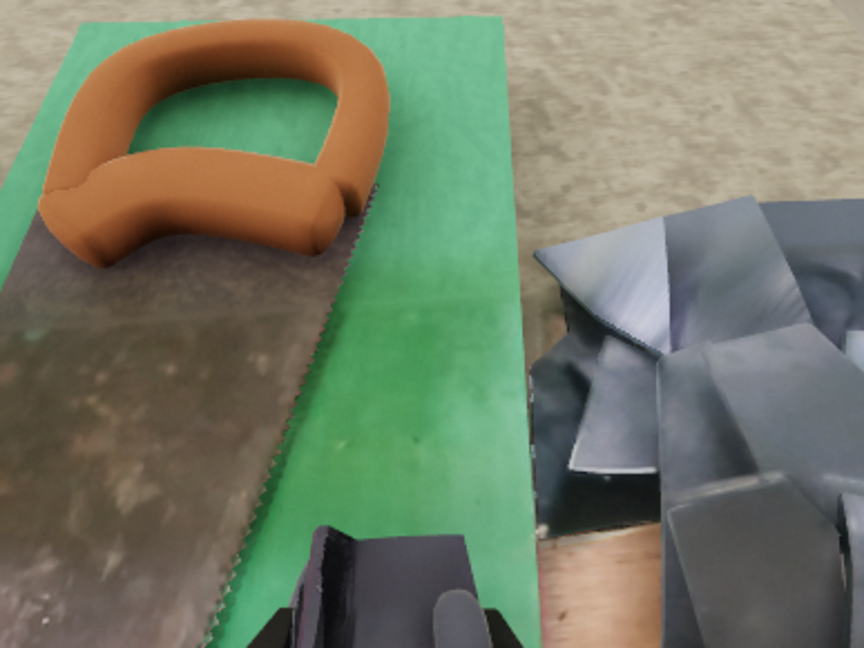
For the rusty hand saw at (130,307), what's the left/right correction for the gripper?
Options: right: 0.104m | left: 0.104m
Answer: left: 0.104m
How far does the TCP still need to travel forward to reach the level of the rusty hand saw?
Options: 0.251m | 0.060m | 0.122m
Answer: 0.122m
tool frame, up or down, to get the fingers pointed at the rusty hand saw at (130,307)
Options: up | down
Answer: up
